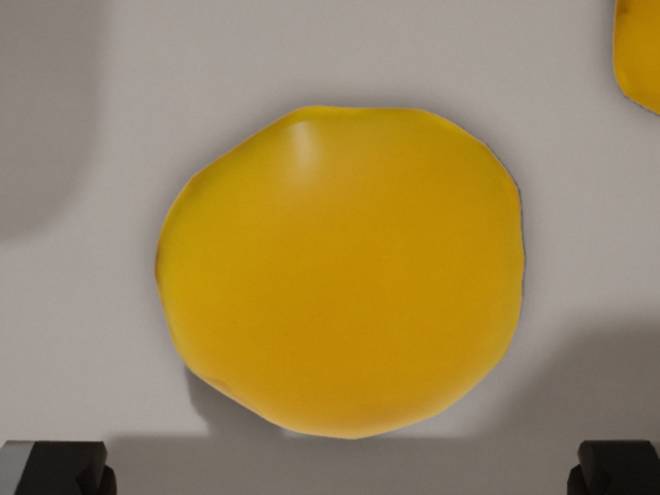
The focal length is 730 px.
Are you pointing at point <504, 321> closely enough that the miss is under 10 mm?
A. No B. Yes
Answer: A.
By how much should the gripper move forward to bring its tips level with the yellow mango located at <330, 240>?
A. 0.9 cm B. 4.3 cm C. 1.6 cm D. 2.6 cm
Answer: D.
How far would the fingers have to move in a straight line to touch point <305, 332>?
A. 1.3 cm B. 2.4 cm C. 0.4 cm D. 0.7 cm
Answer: B.
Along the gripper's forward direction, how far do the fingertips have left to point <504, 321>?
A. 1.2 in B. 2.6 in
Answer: A.
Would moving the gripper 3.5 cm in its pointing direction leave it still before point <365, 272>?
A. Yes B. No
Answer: B.
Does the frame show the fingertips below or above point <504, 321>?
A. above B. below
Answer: B.
